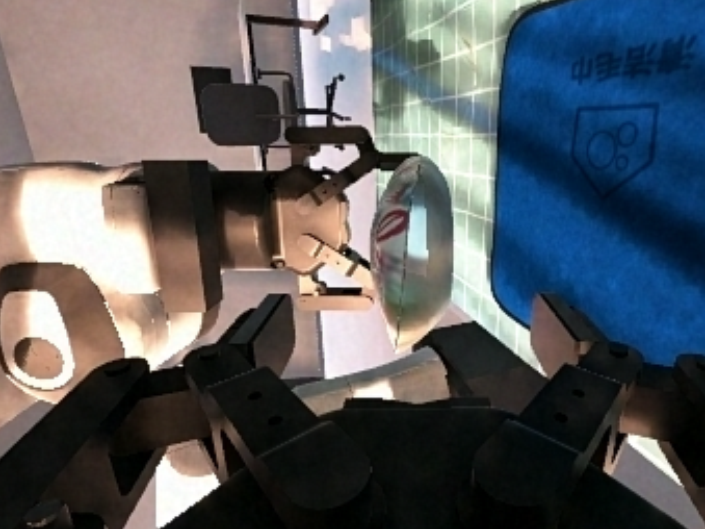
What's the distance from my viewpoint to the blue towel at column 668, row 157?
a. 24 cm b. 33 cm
a

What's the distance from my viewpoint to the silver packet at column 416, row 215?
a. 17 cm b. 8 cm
a

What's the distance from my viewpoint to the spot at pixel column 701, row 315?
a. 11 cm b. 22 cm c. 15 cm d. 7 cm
b

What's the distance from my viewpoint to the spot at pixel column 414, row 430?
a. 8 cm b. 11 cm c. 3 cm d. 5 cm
a

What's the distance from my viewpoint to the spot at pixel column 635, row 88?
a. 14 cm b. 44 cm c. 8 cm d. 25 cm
d

